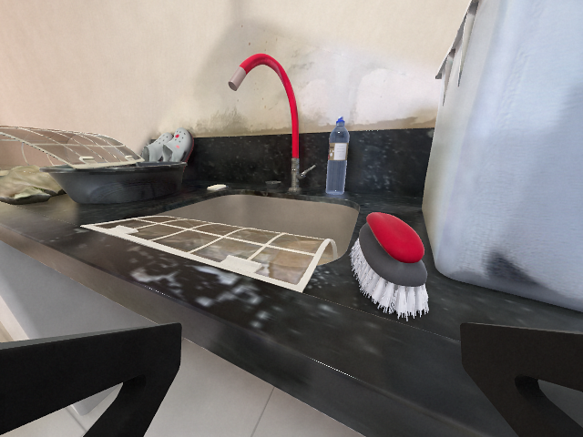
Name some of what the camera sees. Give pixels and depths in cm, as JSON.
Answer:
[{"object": "red gooseneck tap", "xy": [295, 170], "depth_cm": 63.4}, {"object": "clear plastic bottle", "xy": [333, 172], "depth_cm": 57.6}, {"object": "curved translucent grid panel", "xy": [81, 145], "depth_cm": 53.1}, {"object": "grey clog", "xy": [185, 141], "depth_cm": 81.9}]

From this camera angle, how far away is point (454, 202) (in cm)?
18.6

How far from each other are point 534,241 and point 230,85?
54.2 centimetres

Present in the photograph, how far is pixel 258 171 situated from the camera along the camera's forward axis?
77.3cm

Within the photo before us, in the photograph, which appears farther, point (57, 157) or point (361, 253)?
point (57, 157)

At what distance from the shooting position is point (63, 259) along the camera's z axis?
0.229 metres

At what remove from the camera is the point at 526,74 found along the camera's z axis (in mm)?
133

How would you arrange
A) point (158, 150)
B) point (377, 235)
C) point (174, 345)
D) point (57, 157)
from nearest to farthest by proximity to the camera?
point (174, 345), point (377, 235), point (57, 157), point (158, 150)

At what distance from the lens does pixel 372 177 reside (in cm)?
60.8

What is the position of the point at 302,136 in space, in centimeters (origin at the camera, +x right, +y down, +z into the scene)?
(4.0, -28.9, 65.6)

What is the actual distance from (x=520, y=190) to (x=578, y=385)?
0.185m

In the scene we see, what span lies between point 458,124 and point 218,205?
25.62 inches

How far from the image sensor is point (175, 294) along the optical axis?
155 mm

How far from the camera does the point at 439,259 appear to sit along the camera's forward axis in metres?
0.211

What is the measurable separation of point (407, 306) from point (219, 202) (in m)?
0.644

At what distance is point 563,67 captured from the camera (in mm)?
124

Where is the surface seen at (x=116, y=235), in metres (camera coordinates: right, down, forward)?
(-0.265, 0.025, 0.283)

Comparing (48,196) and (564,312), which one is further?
(48,196)
